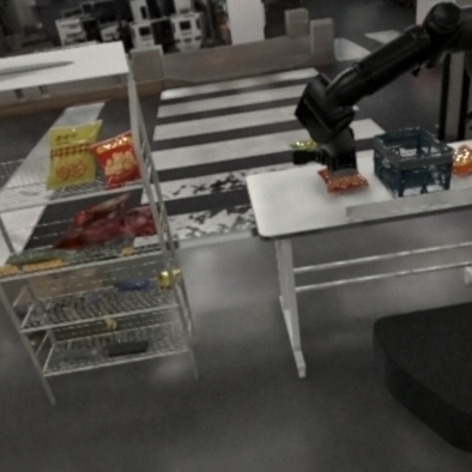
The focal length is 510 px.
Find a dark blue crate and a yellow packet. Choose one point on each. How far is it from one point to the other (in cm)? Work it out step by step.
Dark blue crate: at (398, 187), depth ≈ 185.1 cm
Yellow packet: at (64, 149), depth ≈ 191.4 cm
Offset across the image ≈ 124.6 cm
Depth offset = 191.4 − 185.1 = 6.3 cm
Total distance = √(offset across the image² + depth offset²) = √(124.6² + 6.3²) = 124.8 cm
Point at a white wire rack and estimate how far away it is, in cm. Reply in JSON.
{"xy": [44, 73], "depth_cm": 183.3}
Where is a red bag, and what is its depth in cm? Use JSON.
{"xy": [95, 224], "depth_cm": 206.0}
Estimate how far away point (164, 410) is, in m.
2.197
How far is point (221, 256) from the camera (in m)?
3.234
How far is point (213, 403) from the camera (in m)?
2.197
